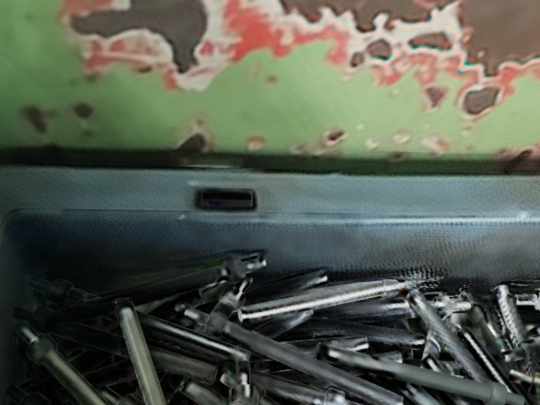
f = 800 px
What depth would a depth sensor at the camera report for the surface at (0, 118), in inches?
10.2

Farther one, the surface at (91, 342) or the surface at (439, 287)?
surface at (439, 287)

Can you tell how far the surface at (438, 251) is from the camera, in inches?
11.2

